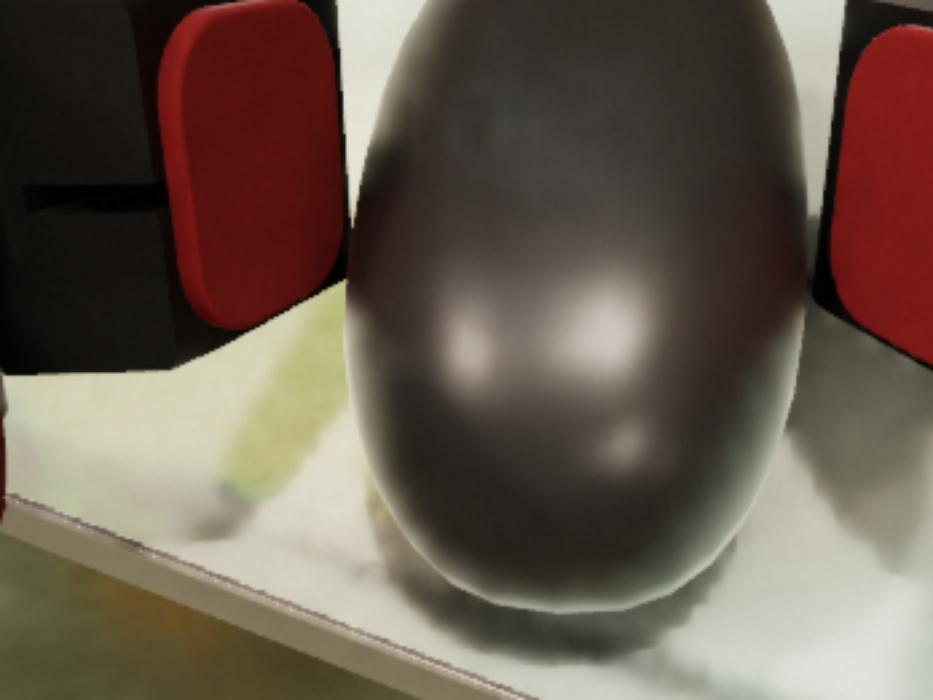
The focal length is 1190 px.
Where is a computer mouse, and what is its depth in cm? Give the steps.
Pixel: (521, 274)
Edges: (348, 252), (806, 274)
Size in pixels = √((806 − 348)² + (274 − 252)²) = 459 px
Actual size ≈ 5.4 cm
Distance from the camera = focal length × actual size / size in pixels = 1190 × 5.4 / 459 = 14.0 cm
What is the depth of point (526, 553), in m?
0.131
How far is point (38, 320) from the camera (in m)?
0.124
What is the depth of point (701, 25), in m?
0.149
